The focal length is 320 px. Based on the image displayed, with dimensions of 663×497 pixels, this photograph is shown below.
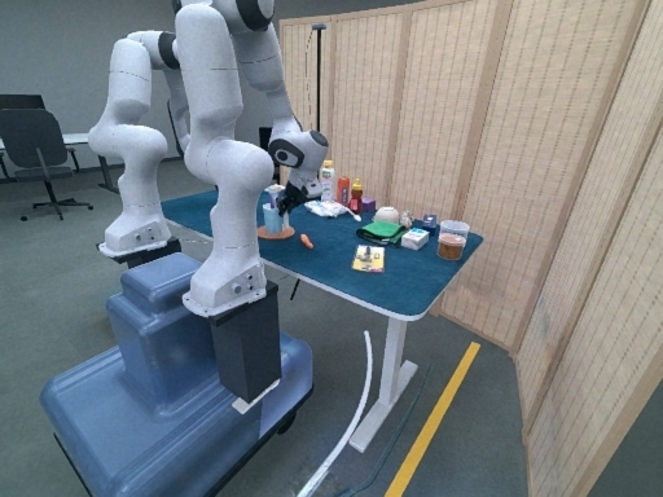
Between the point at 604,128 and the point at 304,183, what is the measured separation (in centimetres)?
116.4

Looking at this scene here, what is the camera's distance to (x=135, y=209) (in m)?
1.05

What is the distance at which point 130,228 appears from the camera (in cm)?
104.3

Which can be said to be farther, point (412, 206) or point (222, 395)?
point (412, 206)

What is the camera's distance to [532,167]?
4.835 feet

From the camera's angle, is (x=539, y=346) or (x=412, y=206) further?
(x=412, y=206)

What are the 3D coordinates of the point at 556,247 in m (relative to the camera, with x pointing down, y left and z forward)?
(-0.003, -1.017, 1.447)

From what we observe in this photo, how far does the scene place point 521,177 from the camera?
59.95 inches

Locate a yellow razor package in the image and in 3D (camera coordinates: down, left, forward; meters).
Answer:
[364,256], at (0.028, -0.109, 1.058)

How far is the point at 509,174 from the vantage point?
1560mm

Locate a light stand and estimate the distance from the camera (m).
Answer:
(317, 26), 1.718 m

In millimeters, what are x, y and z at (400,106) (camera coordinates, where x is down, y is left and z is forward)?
(-848, -414, 1912)

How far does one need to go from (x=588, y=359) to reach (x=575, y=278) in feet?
1.15

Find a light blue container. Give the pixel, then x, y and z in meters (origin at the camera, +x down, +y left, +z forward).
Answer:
[272, 224], at (-0.092, 0.227, 1.229)

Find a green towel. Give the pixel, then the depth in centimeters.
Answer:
(378,231), 125.1 centimeters

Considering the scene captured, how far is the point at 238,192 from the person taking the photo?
0.70 metres

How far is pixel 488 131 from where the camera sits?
5.221 ft

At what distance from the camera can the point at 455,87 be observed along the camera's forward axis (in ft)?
5.44

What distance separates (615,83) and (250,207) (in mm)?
1409

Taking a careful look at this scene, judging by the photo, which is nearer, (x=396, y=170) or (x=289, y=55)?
(x=396, y=170)

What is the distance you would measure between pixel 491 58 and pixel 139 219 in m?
1.66
